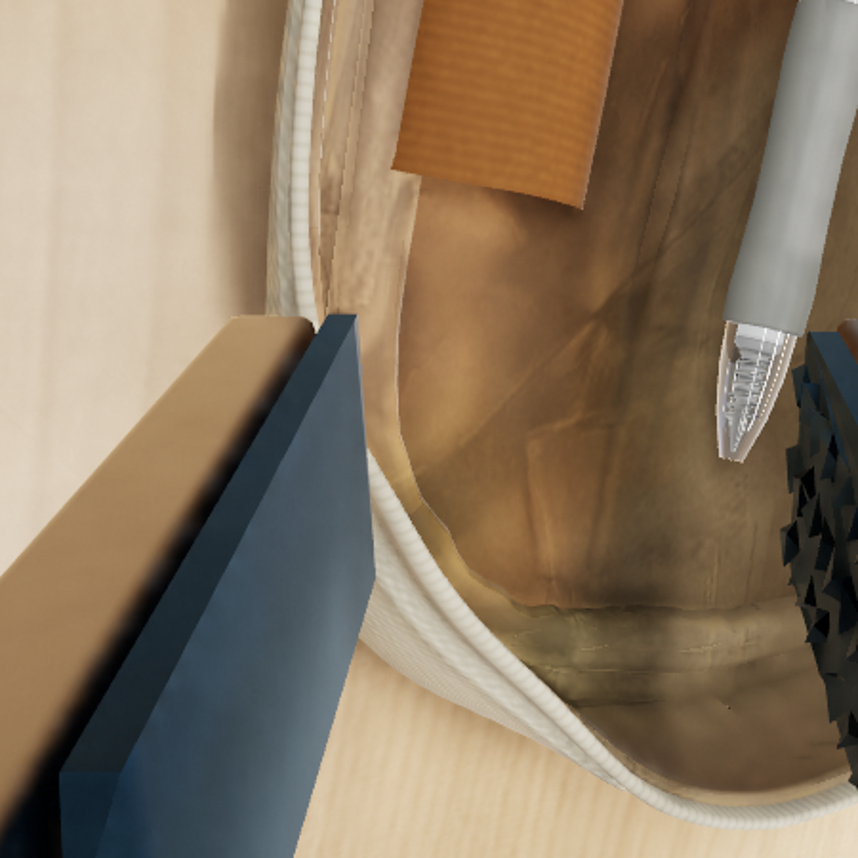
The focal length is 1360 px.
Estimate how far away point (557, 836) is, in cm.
18.6
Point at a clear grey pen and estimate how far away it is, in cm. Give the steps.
Position in the image: (813, 164)
Edges: (774, 105), (851, 123)
Size in the image = sqrt((851 - 774)**2 + (123 - 105)**2) = 79 px
Real size ~ 1.0 cm
Distance from the camera = focal length * real size / size in the image = 1360 * 1.0 / 79 = 17.2 cm
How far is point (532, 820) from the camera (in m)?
0.18
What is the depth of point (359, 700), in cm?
16.1
